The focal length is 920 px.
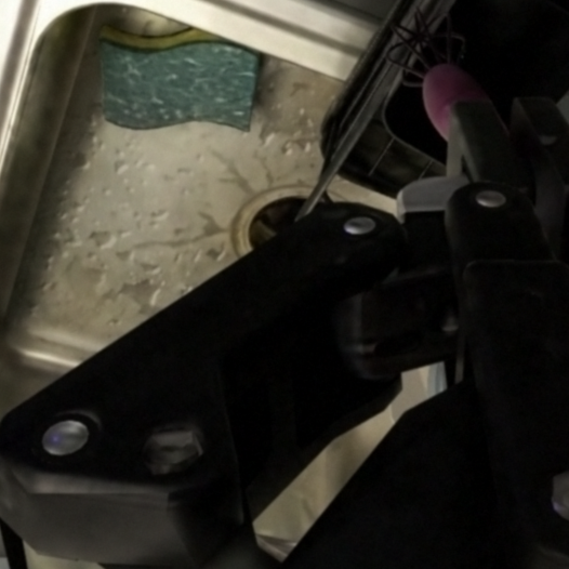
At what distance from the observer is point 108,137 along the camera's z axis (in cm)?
71.4

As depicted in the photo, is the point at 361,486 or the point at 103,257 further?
the point at 103,257

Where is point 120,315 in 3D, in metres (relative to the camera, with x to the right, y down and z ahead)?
(-0.148, 0.026, 0.854)

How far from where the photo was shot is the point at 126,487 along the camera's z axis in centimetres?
8.1

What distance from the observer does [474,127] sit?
0.15m

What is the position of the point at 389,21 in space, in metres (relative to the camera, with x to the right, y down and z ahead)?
(0.051, -0.129, 0.437)

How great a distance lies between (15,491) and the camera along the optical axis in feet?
0.28

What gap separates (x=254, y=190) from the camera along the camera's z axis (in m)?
0.75

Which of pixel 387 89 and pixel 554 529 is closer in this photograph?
pixel 554 529

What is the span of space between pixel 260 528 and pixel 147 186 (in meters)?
0.33

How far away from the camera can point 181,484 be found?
0.266ft

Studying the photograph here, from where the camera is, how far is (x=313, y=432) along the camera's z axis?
11.9cm

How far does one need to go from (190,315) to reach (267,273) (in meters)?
0.01

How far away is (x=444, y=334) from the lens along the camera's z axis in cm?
12.4

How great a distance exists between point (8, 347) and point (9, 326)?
0.03 m

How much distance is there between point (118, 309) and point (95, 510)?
77.9cm

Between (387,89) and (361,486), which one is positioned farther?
(387,89)

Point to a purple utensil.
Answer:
(448, 85)
